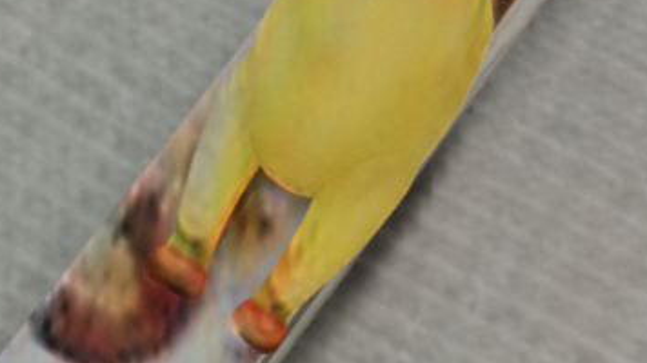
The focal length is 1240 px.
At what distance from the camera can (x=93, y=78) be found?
1.016 ft

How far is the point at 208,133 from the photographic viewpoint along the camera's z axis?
246mm

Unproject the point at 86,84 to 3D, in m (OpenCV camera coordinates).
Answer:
(-0.059, -0.024, 0.309)

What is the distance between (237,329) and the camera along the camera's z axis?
0.244 metres

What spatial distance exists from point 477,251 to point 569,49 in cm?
5.7

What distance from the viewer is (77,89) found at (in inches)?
12.17

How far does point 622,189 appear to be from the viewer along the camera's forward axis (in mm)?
299

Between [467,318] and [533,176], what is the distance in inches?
1.52

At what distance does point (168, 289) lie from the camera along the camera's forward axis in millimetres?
249

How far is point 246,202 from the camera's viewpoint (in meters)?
0.256

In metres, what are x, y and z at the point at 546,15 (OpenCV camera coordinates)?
(0.057, -0.042, 0.312)

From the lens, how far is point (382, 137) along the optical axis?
0.238 meters

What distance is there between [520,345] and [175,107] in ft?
0.334

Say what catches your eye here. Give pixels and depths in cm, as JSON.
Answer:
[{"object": "yellow rubber chicken", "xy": [344, 15], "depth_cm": 24.1}]

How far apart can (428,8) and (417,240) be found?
7.3cm
